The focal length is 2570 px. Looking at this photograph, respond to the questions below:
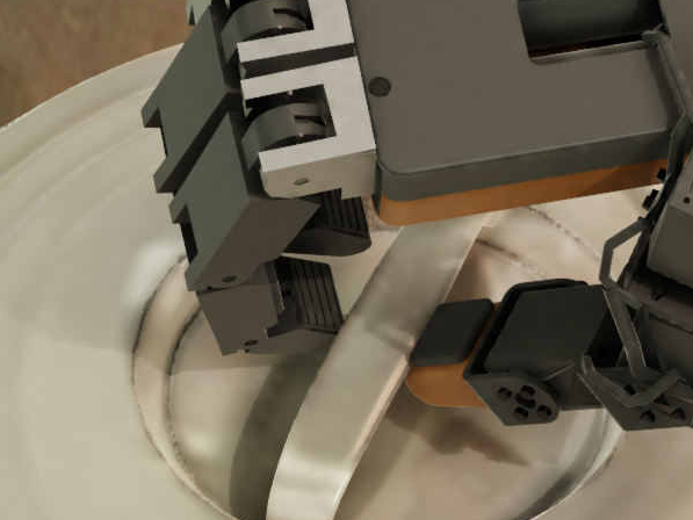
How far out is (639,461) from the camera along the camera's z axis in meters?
0.71

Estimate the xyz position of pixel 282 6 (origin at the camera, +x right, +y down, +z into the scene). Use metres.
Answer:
(-0.016, -0.062, 0.630)

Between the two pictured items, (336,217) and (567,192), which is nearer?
(567,192)

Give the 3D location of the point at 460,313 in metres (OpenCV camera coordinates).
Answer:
(0.032, 0.015, 0.717)

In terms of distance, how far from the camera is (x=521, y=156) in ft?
2.02

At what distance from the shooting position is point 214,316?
69.1cm

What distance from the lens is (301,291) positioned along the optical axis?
72.4cm

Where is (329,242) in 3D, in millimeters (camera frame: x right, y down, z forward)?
(-5, -5, 743)

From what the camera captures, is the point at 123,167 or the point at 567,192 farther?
the point at 123,167

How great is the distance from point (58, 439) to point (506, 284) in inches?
5.79

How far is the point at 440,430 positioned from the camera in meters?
0.74

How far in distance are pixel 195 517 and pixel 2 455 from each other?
62 mm

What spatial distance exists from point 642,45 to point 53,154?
0.24 metres

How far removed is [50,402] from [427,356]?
10.8cm

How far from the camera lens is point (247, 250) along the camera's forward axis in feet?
2.14

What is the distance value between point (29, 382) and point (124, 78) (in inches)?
5.73

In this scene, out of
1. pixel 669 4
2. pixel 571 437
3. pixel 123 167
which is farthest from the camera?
pixel 123 167

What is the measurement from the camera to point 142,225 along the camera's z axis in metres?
0.78

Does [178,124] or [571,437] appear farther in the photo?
[571,437]

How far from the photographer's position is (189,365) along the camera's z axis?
29.77 inches

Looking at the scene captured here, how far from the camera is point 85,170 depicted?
80.1 centimetres

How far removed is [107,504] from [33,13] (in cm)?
46.1

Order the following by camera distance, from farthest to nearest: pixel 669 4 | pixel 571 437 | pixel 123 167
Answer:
pixel 123 167, pixel 571 437, pixel 669 4
